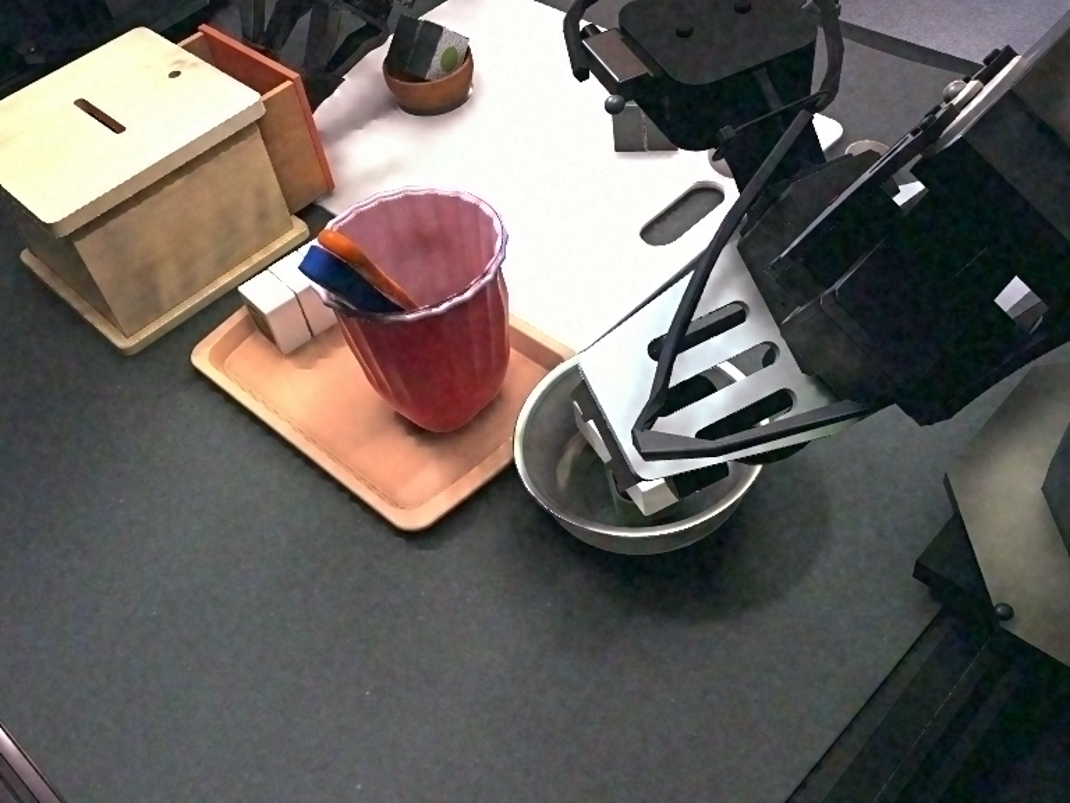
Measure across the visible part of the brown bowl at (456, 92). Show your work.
Actual size: about 6.1 cm
Edge pixels: (390, 90), (472, 77)
Apparent size = sqrt((472 - 390)^2 + (90 - 77)^2) = 83 px
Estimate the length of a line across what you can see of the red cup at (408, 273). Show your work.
Actual size: about 12.5 cm
Edge pixels: (407, 185), (411, 420)
Apparent size = sqrt((411 - 407)^2 + (420 - 185)^2) = 235 px
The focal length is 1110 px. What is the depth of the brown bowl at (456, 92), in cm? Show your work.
Distance from the camera = focal length * actual size / apparent size = 1110 * 6.1 / 83 = 81.6 cm
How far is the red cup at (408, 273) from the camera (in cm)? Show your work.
Distance from the camera = focal length * actual size / apparent size = 1110 * 12.5 / 235 = 59.0 cm
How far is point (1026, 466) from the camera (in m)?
0.53
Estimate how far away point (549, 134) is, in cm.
78.7
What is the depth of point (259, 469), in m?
0.63
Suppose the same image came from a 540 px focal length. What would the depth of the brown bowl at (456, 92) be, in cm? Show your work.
Distance from the camera = focal length * actual size / apparent size = 540 * 6.1 / 83 = 39.7 cm
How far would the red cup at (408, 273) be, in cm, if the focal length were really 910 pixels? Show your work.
Distance from the camera = focal length * actual size / apparent size = 910 * 12.5 / 235 = 48.4 cm
